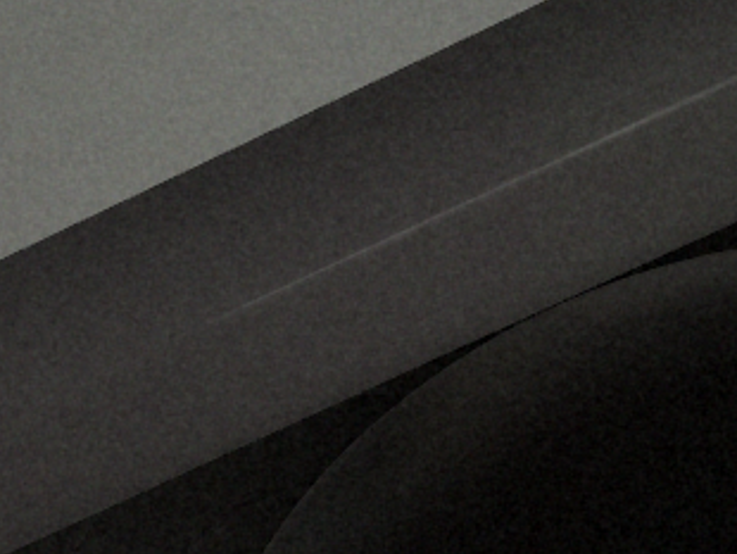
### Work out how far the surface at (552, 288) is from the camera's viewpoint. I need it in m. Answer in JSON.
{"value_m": 0.064}

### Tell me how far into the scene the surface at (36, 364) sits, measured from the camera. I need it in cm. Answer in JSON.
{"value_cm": 5.8}

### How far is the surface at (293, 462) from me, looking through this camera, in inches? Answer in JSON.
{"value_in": 5.8}

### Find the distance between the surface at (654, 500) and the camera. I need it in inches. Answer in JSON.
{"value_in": 3.4}

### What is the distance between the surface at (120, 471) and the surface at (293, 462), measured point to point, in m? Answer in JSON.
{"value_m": 0.086}

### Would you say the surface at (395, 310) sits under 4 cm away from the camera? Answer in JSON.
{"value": false}

